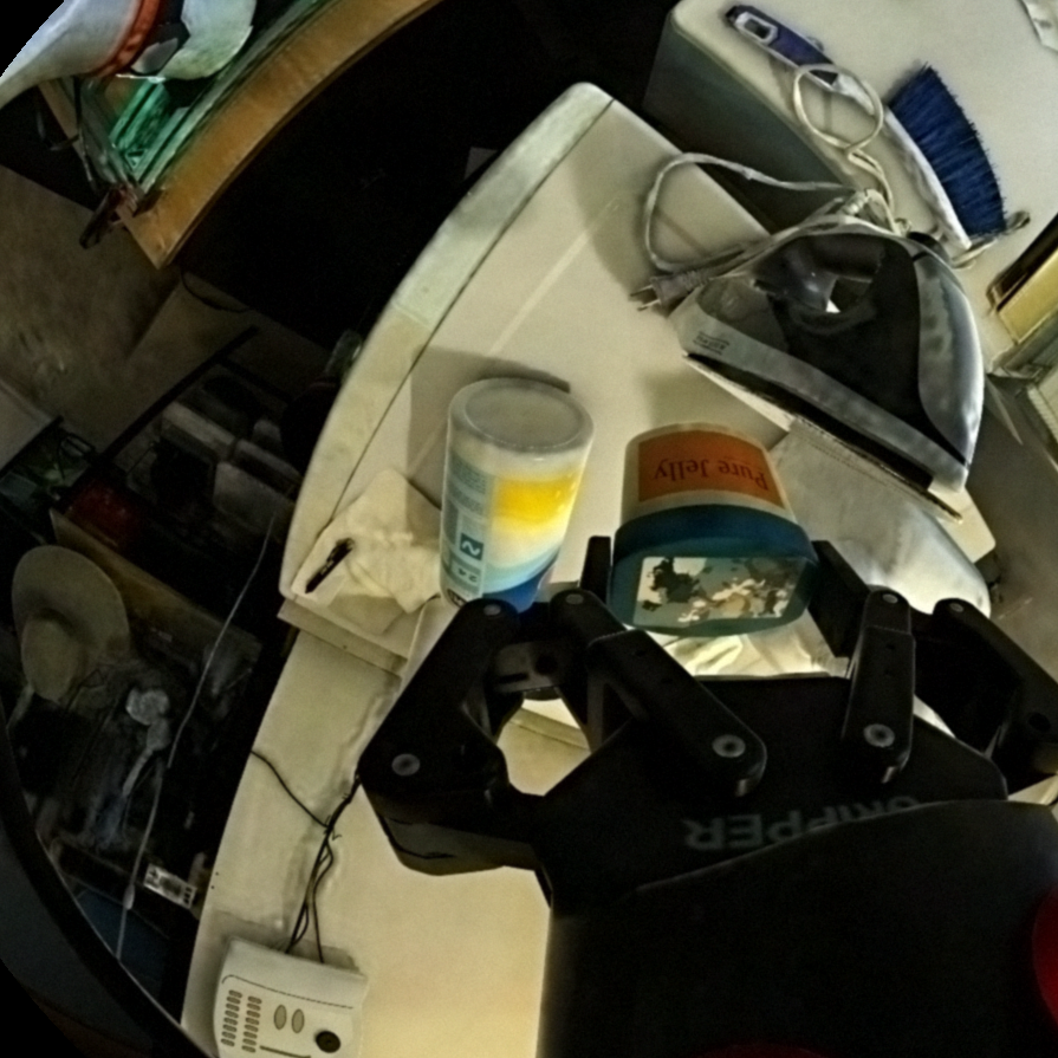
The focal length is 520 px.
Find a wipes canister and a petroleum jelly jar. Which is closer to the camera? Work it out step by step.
Wipes canister: pixel (536, 429), depth ≈ 35.9 cm
Petroleum jelly jar: pixel (745, 466), depth ≈ 17.2 cm
Comparison: 17.2 < 35.9
Closer to the camera: petroleum jelly jar
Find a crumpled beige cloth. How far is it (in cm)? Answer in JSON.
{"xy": [407, 576], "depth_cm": 54.3}
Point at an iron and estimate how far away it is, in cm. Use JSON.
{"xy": [773, 342], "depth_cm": 22.9}
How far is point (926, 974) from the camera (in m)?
0.02
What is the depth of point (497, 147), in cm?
105.2
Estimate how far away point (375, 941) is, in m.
0.48
